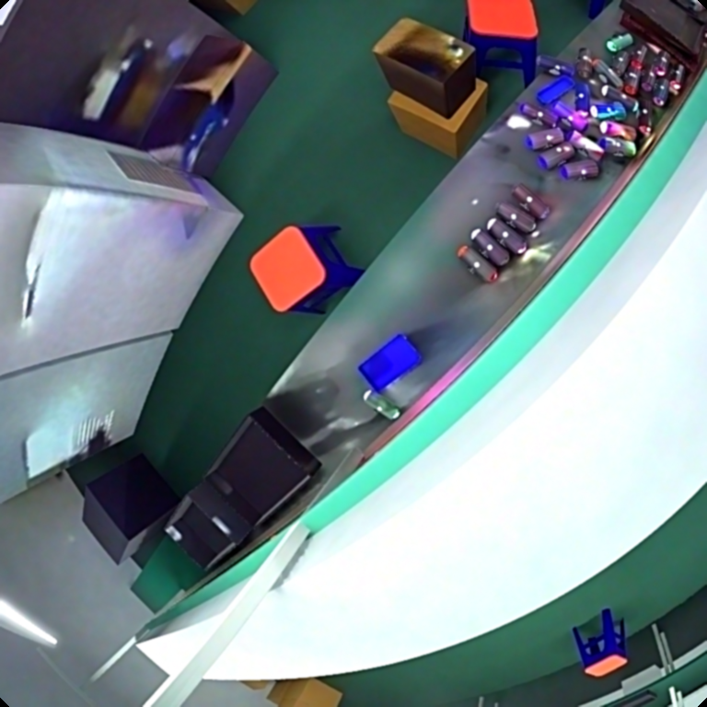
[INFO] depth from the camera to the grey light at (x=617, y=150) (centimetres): 60.4
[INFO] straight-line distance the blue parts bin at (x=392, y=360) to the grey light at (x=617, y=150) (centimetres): 90.4
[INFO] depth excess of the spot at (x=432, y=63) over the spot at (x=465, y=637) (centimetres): 39.8
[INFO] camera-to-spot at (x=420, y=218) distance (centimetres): 86.2
